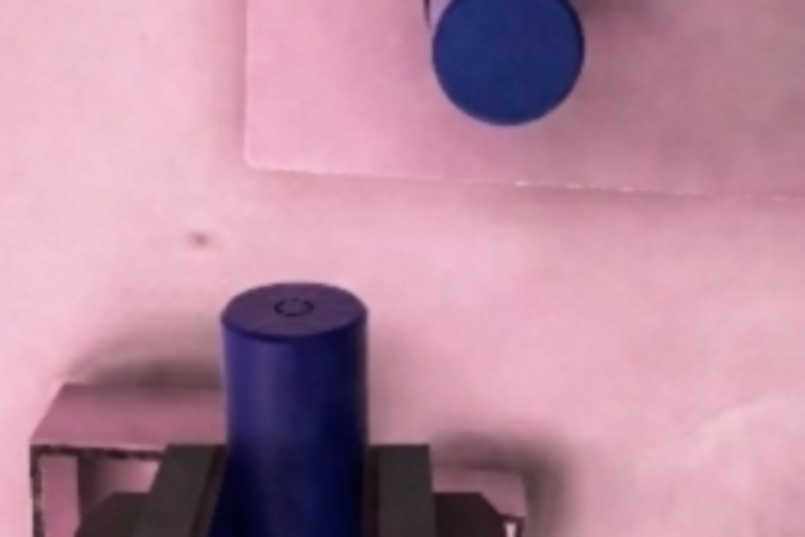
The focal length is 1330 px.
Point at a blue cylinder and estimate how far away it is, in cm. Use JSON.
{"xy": [487, 55], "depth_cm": 13.4}
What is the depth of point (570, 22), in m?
0.13
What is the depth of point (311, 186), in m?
0.19
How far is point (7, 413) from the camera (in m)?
0.20
